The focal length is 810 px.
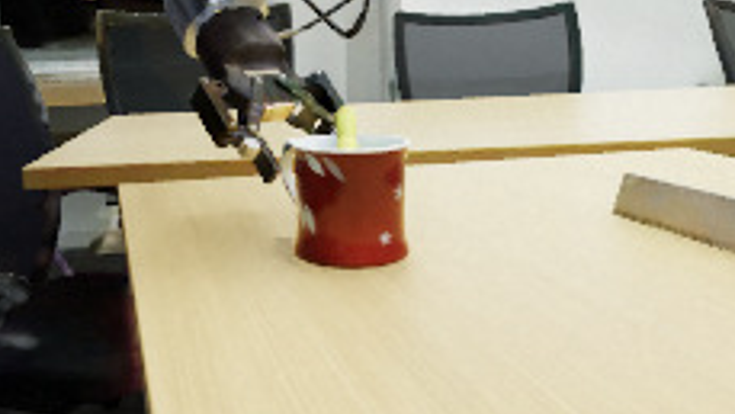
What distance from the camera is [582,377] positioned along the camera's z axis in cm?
45.1

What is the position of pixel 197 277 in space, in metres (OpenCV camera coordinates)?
(-0.128, 0.053, 0.598)

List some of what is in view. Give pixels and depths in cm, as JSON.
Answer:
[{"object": "red mug", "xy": [361, 232], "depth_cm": 61.7}]

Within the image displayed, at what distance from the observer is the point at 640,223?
76.8cm

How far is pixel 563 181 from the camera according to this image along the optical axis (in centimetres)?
96.1

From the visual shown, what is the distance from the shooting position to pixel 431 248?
26.94 inches

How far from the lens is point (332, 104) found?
751 millimetres

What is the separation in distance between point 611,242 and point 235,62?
1.141 ft

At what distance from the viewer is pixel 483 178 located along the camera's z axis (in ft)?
3.215

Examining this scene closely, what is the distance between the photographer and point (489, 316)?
0.535 m

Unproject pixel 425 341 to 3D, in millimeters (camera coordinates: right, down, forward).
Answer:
(31, 78, 490)

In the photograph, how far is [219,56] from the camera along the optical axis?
0.710 metres
